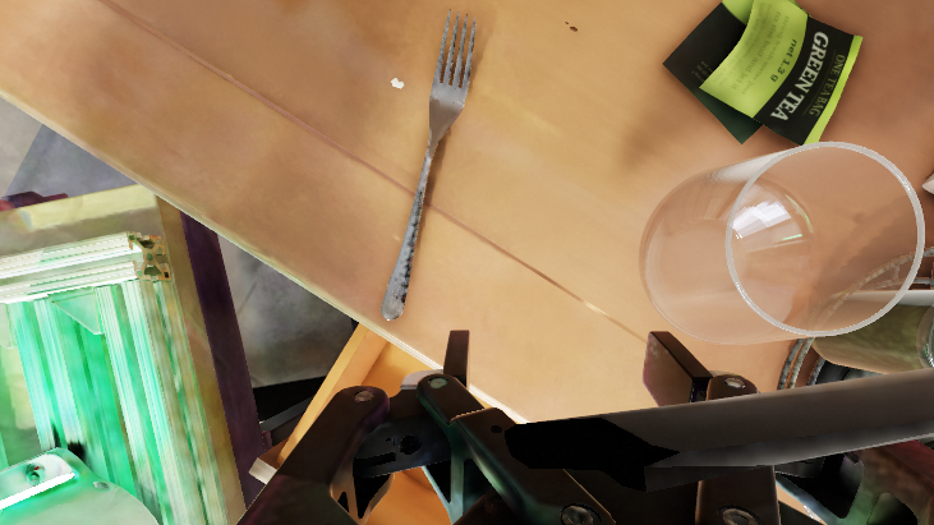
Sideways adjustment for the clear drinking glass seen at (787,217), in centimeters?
13.7 cm right
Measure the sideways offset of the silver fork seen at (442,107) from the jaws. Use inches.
2.0 in left
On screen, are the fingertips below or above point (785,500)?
Above
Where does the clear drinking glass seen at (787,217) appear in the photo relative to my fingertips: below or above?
Above
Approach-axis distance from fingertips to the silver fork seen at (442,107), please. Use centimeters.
Approx. 14.4 cm
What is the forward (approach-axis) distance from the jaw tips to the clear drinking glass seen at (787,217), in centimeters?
Approx. 9.1 cm
